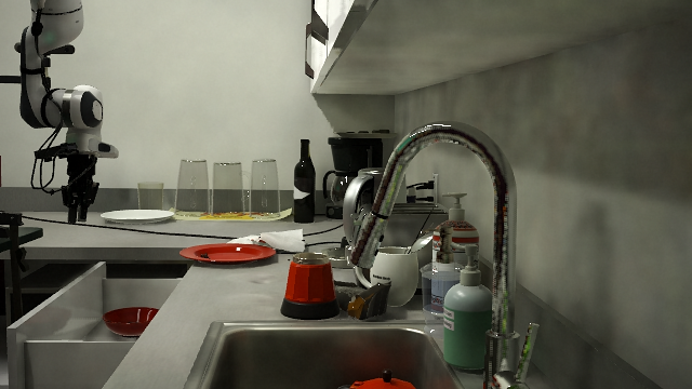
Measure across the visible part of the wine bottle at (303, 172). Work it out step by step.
Actual size ≈ 30.8 cm
Endpoints: (303, 139), (303, 223)
Size in pixels = 223 - 139 = 84 px
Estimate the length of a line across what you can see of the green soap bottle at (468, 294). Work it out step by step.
Actual size ≈ 18.8 cm
Endpoints: (466, 369), (470, 244)
Size in pixels = √((470 - 466)² + (369 - 244)²) = 125 px
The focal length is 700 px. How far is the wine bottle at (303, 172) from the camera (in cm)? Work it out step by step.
Depth = focal length × actual size / size in pixels = 700 × 30.8 / 84 = 256.7 cm
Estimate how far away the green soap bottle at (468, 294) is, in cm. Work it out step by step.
Depth = focal length × actual size / size in pixels = 700 × 18.8 / 125 = 105.3 cm
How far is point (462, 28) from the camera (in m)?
0.82
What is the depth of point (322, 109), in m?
2.79
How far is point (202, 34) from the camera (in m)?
2.73
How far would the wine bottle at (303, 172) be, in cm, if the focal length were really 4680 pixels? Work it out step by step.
Depth = focal length × actual size / size in pixels = 4680 × 30.8 / 84 = 1716.0 cm
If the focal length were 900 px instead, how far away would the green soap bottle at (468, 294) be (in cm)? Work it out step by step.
Depth = focal length × actual size / size in pixels = 900 × 18.8 / 125 = 135.4 cm
